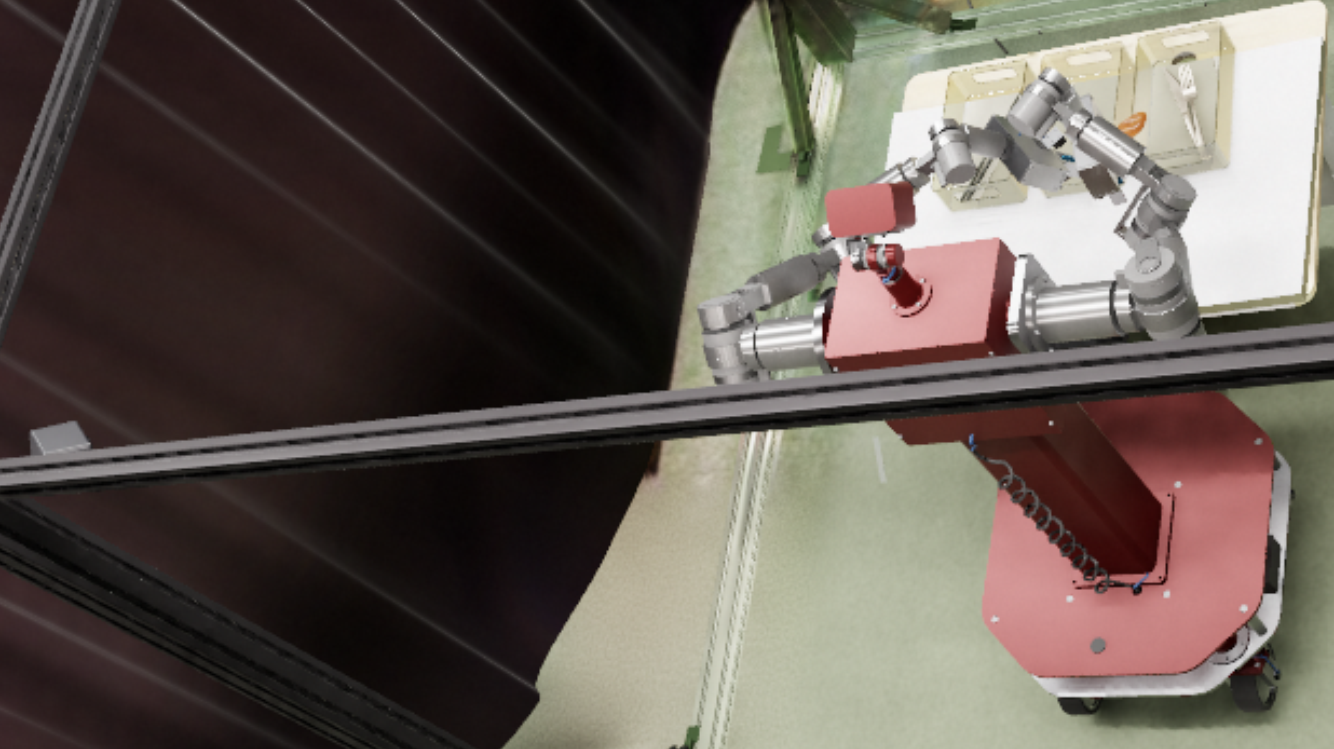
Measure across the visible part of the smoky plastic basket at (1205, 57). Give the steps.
Physical span: about 17.1 cm
Opposite edges: (1133, 94), (1232, 99)
Span in pixels = sqrt((1232 - 1133)^2 + (99 - 94)^2) = 99 px
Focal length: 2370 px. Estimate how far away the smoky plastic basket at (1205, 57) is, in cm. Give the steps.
Depth = focal length * physical span / span in pixels = 2370 * 17.1 / 99 = 409.4 cm
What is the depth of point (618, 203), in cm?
510.3
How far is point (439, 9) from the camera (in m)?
4.649
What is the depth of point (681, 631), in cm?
492.0
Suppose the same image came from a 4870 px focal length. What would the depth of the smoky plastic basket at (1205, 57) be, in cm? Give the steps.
Depth = focal length * physical span / span in pixels = 4870 * 17.1 / 99 = 841.2 cm
